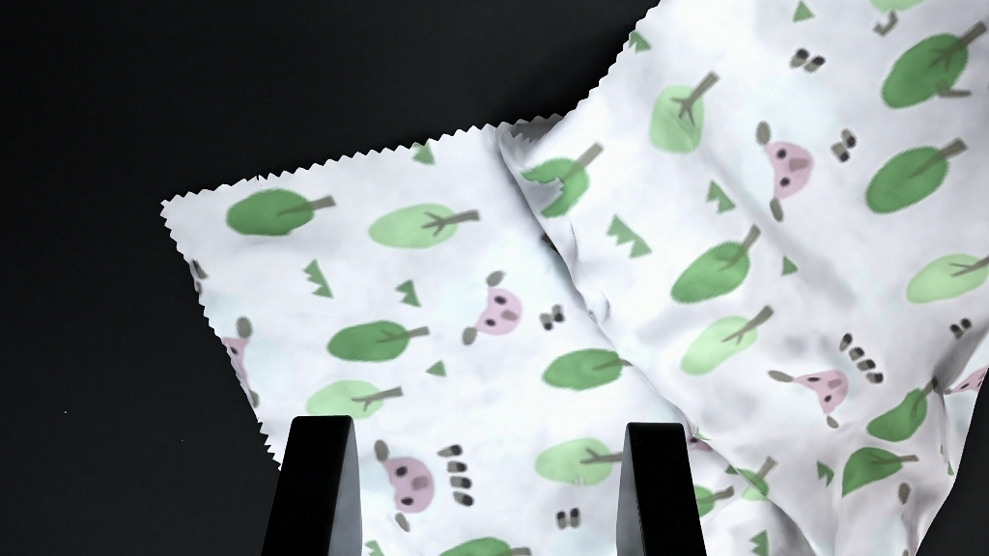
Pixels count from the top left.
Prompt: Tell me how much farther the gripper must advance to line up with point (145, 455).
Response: 10.2 centimetres

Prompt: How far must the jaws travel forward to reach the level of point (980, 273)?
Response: 9.7 centimetres

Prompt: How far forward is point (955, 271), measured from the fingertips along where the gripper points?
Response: 9.9 centimetres

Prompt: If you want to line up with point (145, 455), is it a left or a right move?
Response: left

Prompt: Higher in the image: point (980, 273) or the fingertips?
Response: point (980, 273)

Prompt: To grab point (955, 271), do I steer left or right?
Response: right

